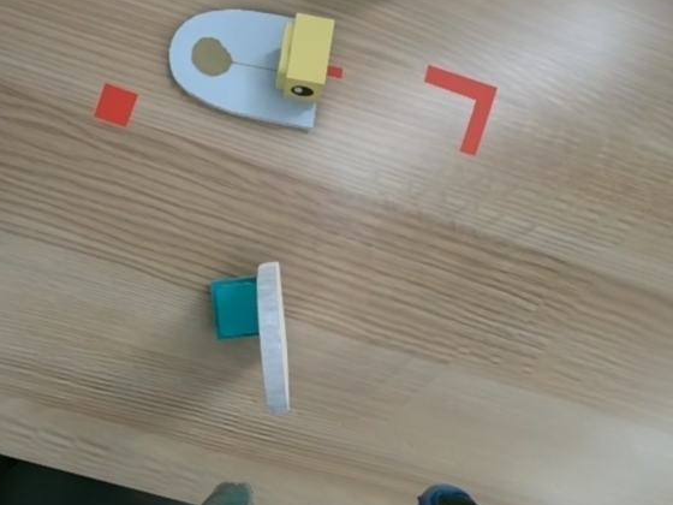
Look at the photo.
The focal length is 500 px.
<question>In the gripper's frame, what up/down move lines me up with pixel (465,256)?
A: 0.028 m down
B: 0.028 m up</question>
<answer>A</answer>
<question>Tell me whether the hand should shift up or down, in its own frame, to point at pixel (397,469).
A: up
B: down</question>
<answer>B</answer>
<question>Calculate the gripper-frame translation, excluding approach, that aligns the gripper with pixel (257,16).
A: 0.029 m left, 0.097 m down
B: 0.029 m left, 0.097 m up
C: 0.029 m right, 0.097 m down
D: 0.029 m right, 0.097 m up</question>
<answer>B</answer>
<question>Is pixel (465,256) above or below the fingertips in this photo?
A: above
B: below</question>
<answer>A</answer>
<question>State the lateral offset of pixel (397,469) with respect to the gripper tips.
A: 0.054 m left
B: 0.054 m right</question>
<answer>B</answer>
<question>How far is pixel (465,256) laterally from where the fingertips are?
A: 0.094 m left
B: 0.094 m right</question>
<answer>B</answer>
